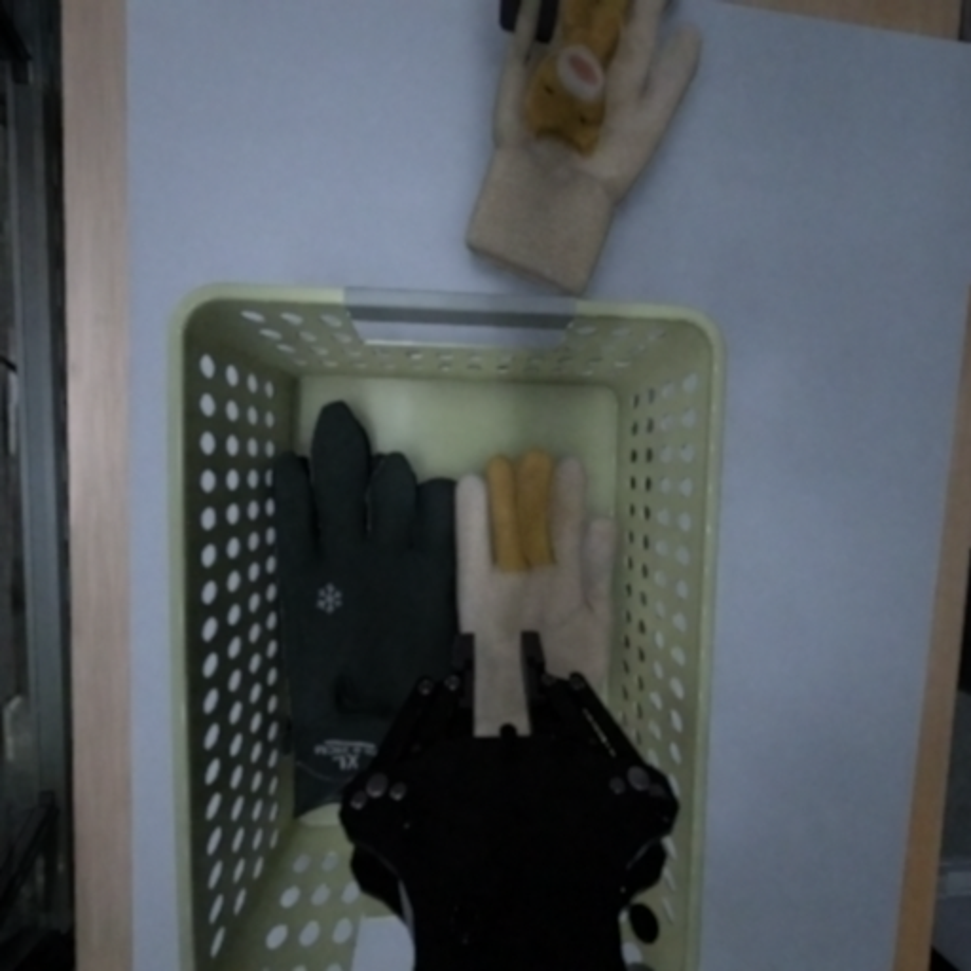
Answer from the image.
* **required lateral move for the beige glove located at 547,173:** right
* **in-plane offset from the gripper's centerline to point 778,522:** right: 18 centimeters, up: 2 centimeters
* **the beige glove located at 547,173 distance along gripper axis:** 11 centimeters
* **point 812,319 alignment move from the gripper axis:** right: 20 centimeters, up: 14 centimeters
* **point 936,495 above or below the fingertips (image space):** above
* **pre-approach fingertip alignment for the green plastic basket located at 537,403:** right: 3 centimeters, up: 9 centimeters
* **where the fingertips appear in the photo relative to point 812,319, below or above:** below
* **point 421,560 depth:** 21 centimeters
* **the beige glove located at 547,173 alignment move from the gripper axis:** right: 3 centimeters, up: 21 centimeters
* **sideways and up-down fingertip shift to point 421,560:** left: 4 centimeters, up: 2 centimeters
